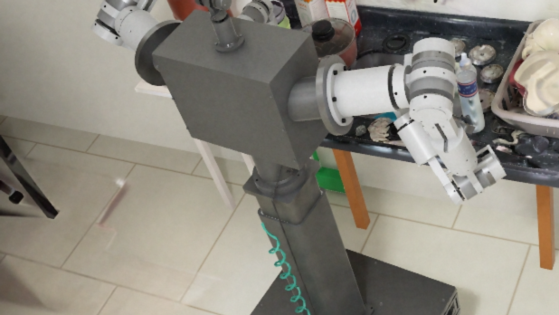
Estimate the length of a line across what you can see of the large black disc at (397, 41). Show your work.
Physical span ≈ 9.5 cm
Edge pixels: (381, 46), (410, 39)
Span in pixels = sqrt((410 - 381)^2 + (46 - 39)^2) = 30 px
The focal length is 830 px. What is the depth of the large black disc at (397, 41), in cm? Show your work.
Depth = focal length * physical span / span in pixels = 830 * 9.5 / 30 = 262.8 cm
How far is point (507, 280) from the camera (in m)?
3.032
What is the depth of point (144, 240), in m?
3.539
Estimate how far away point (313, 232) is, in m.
2.138
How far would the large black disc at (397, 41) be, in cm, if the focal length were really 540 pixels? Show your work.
Depth = focal length * physical span / span in pixels = 540 * 9.5 / 30 = 171.0 cm
